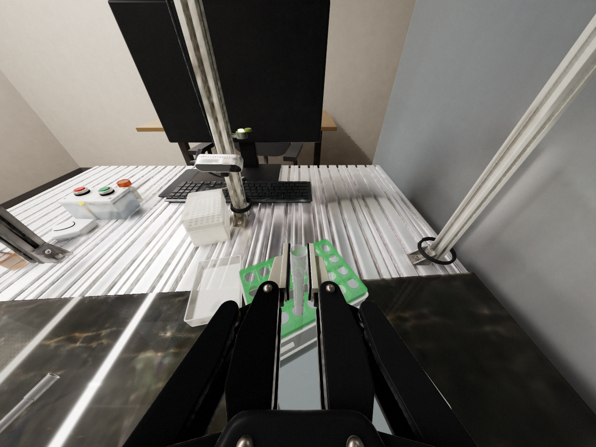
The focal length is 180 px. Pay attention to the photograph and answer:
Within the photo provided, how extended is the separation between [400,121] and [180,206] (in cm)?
78.0

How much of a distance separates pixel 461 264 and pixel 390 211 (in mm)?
201

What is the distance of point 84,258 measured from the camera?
39.8 centimetres

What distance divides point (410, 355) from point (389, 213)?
49.3cm

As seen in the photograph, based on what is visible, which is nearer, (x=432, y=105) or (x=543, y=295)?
(x=543, y=295)

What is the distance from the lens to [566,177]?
9.57 inches

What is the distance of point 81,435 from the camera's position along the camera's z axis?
0.20m

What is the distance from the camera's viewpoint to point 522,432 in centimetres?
20.6

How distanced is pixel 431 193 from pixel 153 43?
84.2 centimetres

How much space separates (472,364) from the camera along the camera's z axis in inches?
9.96

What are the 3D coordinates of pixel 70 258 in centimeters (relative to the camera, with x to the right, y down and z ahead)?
(-49.9, 7.6, 39.8)

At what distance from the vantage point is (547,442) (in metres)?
0.20

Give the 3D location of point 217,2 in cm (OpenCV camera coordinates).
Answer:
(-19.4, -53.2, 43.8)

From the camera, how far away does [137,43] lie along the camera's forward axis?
1.585 feet

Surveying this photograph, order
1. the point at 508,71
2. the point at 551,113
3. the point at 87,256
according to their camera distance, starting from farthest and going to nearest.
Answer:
the point at 87,256
the point at 508,71
the point at 551,113

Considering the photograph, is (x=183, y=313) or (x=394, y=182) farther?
(x=394, y=182)

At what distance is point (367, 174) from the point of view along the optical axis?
0.70 meters
